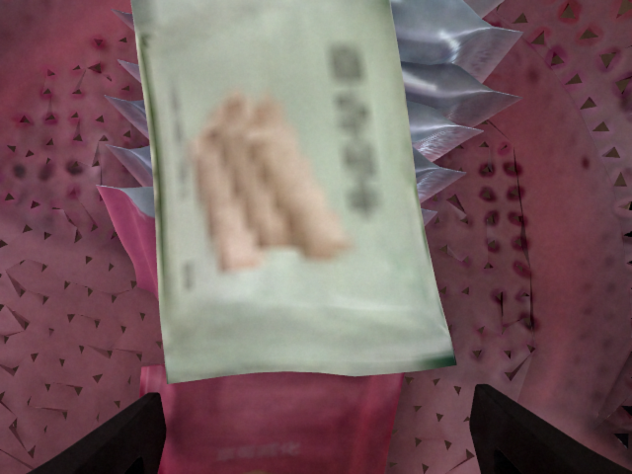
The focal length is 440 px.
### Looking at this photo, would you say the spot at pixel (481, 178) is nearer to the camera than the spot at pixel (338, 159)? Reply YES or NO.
NO

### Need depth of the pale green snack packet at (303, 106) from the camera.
3.4 in

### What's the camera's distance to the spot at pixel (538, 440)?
3.1 in

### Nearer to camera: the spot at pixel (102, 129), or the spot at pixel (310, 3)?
the spot at pixel (310, 3)

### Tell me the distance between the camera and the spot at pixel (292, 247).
3.4 in

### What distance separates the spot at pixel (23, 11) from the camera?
6.0 in

